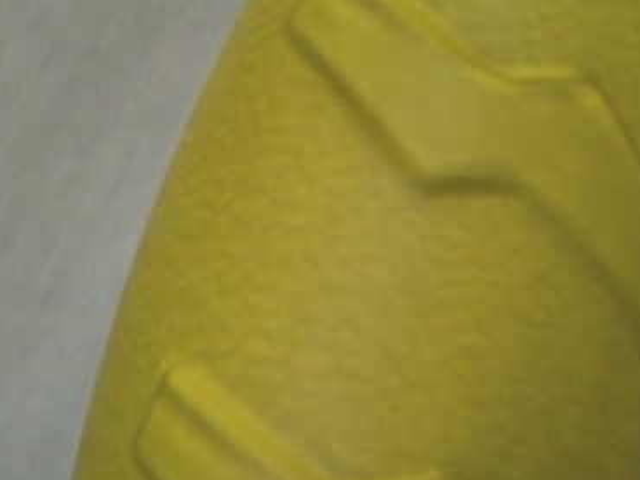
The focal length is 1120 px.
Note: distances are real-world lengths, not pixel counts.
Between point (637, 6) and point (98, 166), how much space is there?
0.464 ft

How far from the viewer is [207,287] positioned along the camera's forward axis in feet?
0.23

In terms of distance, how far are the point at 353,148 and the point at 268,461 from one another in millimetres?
19

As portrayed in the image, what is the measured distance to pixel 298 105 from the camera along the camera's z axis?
0.07 meters

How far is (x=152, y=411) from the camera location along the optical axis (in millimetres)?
68

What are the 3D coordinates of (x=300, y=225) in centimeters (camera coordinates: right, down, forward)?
(-0.1, -0.1, 6.7)

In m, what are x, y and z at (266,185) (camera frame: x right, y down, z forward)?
(-0.003, -0.003, 0.069)

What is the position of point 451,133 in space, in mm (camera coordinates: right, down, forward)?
(8, -6, 66)

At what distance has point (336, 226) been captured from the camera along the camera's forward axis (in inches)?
2.62

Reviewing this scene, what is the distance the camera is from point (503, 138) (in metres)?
0.07

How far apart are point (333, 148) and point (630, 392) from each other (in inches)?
0.95

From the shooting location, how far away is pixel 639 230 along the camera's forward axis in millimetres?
68

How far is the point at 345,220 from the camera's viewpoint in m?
0.07

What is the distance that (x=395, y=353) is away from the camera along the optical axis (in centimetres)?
6.5

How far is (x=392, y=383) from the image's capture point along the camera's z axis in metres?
0.06
